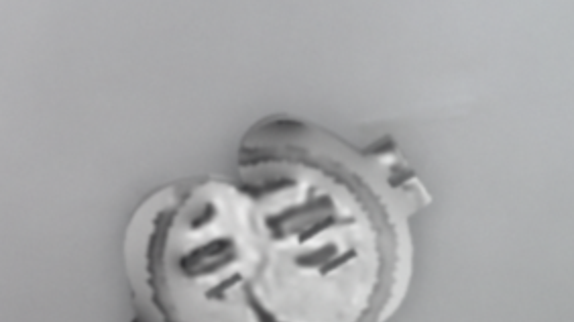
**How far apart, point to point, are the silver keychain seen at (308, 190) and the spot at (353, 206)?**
0.6 cm

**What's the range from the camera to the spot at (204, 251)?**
15.5 cm

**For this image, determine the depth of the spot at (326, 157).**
15.0 cm

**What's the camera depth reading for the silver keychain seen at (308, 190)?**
15.1 cm

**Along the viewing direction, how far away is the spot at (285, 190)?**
15.1 cm

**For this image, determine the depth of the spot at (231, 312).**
15.6 cm

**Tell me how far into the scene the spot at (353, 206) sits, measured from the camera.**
15.2 cm

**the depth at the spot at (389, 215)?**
15.3 cm

